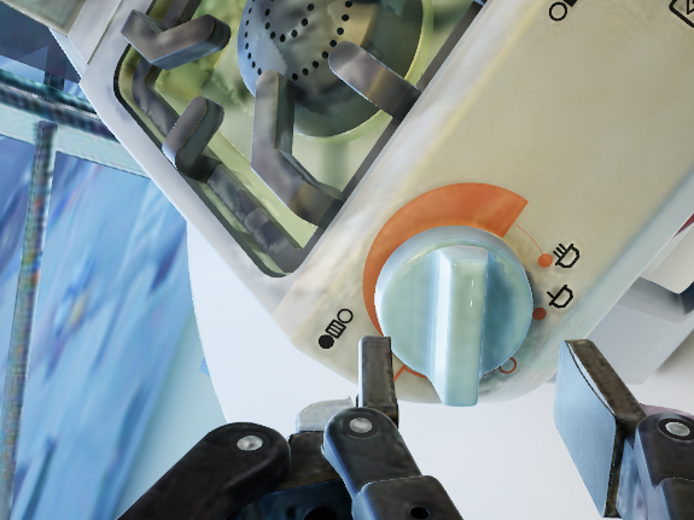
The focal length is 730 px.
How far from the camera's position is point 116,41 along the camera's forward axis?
0.893 feet

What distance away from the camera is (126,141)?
25.9cm

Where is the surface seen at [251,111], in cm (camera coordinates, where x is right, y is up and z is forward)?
(-3.5, 5.5, 27.0)

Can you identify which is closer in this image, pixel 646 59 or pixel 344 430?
pixel 344 430

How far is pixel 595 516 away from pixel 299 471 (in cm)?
44.0

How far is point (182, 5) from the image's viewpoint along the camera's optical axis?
0.863 feet

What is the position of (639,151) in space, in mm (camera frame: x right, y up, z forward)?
(73, 27, 181)

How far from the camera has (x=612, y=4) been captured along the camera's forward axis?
0.170 meters

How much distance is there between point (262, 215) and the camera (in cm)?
22.3

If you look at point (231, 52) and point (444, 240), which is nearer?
point (444, 240)

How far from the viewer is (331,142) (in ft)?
0.795

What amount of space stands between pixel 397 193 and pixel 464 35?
0.043 metres

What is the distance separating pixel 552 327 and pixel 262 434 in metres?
0.105

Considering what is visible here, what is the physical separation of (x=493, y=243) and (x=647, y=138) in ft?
0.152

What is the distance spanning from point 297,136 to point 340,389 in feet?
1.378

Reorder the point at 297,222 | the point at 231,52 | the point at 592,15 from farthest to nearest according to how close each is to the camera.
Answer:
the point at 231,52 > the point at 297,222 > the point at 592,15

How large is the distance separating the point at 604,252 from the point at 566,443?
5.5 centimetres

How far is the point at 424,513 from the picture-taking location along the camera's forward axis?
0.093 metres

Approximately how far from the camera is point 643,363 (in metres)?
0.412

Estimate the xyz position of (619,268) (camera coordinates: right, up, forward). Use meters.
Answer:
(0.074, -0.002, 0.196)

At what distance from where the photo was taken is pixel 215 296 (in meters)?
0.760

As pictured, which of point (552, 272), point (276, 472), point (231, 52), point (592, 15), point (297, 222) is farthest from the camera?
point (231, 52)
